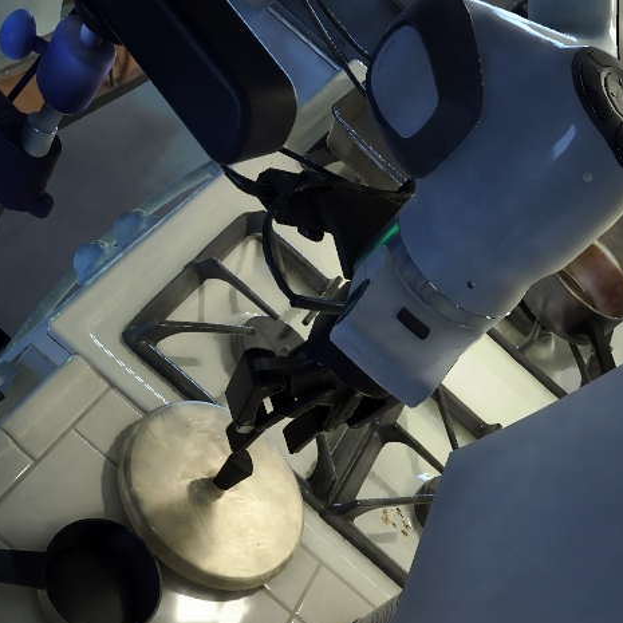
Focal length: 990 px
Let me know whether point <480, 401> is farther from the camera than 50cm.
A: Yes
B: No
A
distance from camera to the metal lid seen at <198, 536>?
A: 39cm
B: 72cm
B
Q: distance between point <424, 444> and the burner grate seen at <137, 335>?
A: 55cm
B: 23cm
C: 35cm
C
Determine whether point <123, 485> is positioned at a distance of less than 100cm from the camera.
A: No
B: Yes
B
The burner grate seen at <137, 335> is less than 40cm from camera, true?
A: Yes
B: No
B
